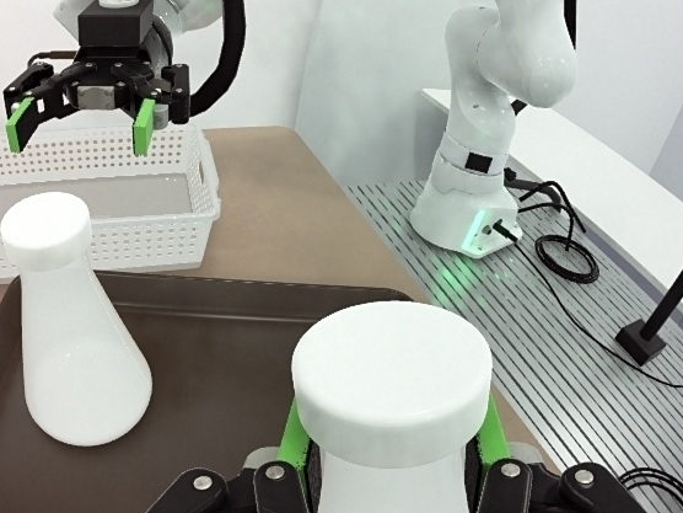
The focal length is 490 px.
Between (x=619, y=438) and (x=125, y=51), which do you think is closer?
(x=125, y=51)

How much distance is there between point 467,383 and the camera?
11.3 cm

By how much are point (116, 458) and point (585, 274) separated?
803 millimetres

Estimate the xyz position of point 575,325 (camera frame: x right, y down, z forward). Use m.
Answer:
(0.380, 0.113, 0.728)

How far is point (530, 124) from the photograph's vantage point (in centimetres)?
150.4

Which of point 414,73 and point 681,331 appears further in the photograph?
point 414,73

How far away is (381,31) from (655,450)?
131.7 centimetres

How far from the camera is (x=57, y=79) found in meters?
0.314

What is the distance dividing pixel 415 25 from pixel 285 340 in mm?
1306

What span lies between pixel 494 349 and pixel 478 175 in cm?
27.3

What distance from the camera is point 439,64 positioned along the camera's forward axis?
1.558m

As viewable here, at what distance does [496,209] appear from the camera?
801 mm

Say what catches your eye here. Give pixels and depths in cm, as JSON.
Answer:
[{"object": "white basket", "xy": [146, 225], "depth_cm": 41.5}, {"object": "white conical flask", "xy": [65, 363], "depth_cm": 27.0}]

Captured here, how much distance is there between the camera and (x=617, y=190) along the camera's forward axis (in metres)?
1.236

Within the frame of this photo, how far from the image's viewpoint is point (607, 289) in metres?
0.825

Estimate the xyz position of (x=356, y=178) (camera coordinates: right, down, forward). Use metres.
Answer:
(0.054, -0.276, 1.734)

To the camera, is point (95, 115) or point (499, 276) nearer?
point (499, 276)

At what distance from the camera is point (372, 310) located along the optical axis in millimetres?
147
